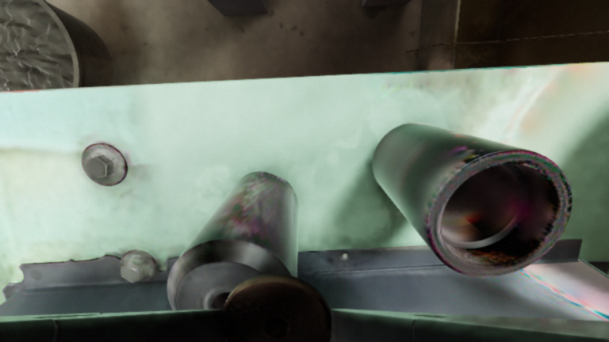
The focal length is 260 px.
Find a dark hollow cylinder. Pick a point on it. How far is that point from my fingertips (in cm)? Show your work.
Where the fingertips would meet: at (285, 323), depth ≈ 7.7 cm
Dark hollow cylinder: at (512, 203), depth ≈ 11.7 cm
Ahead = object depth - fingertip depth = 11.7 - 7.7 = 4.0 cm
Right of the fingertips ≈ 9.9 cm
Down from the fingertips ≈ -3.0 cm
Straight-line distance = sqrt(ahead^2 + right^2 + down^2) = sqrt(4.0^2 + 9.9^2 + (-3.0)^2) = 11.1 cm
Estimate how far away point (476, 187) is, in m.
0.142
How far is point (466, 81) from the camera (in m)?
0.170
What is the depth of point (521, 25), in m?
0.600
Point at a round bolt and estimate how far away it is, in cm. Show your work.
Location: (102, 168)
Opposite edges: (81, 164), (127, 164)
Apparent size = 127 - 81 = 46 px
Physical size ≈ 3.2 cm
Depth = focal length * physical size / apparent size = 260 * 3.2 / 46 = 18.1 cm
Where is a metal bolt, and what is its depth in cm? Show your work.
Location: (134, 267)
Opposite edges: (138, 249), (138, 281)
Apparent size = 281 - 249 = 32 px
Physical size ≈ 2.4 cm
Depth = focal length * physical size / apparent size = 260 * 2.4 / 32 = 19.5 cm
